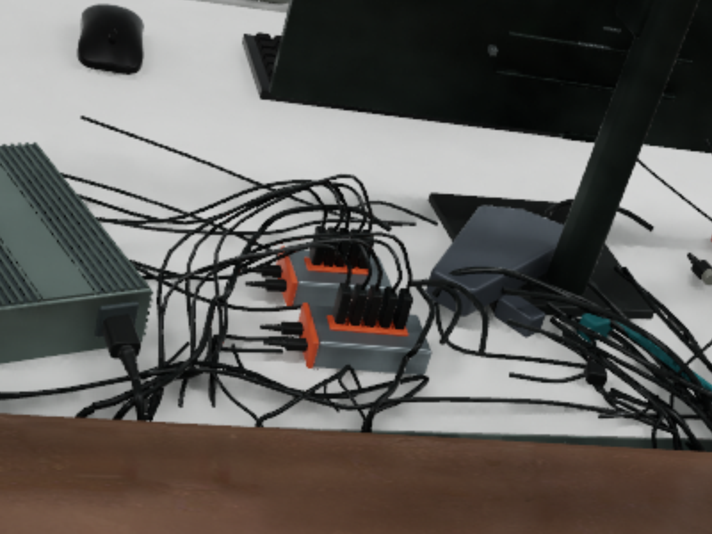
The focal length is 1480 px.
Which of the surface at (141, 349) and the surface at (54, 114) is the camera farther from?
surface at (54, 114)
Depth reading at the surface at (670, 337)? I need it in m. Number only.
1.25
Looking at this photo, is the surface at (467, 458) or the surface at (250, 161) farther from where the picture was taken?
surface at (250, 161)
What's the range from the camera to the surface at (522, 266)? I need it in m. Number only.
1.22
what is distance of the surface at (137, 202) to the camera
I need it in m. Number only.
1.24
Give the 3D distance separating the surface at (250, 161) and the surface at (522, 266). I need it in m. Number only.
0.28
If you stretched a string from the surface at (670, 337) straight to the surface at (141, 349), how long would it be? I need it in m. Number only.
0.46
